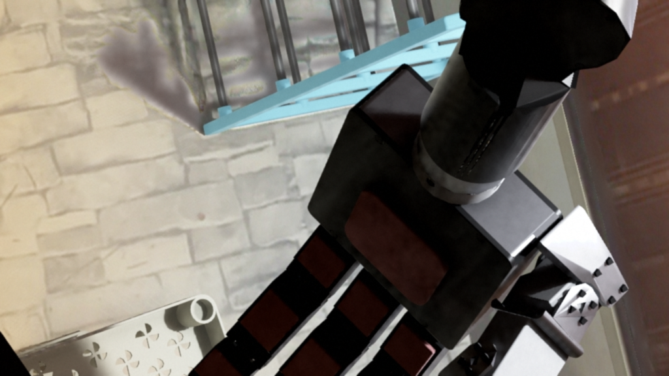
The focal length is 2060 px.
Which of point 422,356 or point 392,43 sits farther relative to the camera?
point 392,43

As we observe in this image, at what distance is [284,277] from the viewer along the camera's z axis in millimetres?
1151

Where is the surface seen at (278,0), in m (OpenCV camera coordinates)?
(-0.044, -0.147, 1.623)

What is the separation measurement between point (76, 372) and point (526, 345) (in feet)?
1.96

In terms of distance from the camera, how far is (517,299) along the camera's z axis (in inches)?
38.77

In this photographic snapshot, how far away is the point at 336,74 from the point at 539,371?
472 mm

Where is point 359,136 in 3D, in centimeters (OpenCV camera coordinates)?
(1.2, -2.4, 97.7)

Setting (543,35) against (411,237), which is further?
(411,237)

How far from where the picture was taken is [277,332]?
3.773ft

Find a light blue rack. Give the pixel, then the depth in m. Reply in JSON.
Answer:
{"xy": [418, 31], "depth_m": 1.295}

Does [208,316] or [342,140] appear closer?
[342,140]

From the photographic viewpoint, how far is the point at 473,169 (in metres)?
0.91

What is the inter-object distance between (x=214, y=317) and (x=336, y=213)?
25.6cm

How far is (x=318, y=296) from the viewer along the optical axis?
1.14m

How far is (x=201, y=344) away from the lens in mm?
1303

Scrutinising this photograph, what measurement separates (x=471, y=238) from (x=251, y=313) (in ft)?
0.74

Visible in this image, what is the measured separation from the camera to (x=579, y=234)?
963 mm

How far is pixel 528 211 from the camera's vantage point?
0.96 m
